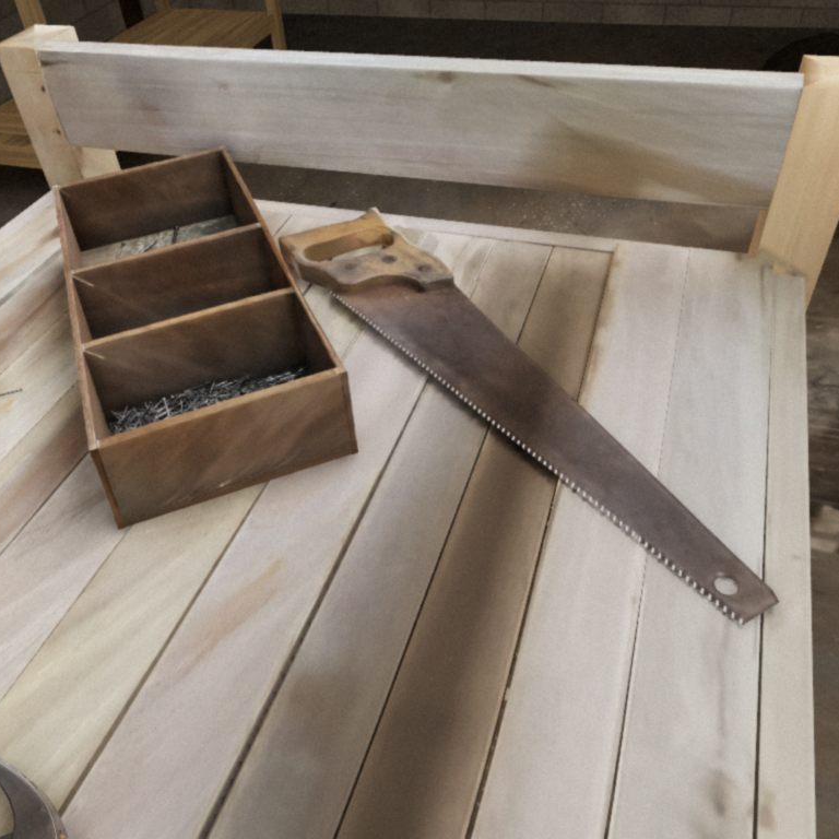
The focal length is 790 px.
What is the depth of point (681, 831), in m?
0.357
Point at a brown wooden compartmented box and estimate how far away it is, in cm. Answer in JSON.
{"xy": [229, 257], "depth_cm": 65.5}
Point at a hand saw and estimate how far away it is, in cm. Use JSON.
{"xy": [468, 362], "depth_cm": 59.9}
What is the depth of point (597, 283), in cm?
67.6
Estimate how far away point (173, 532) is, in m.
0.513
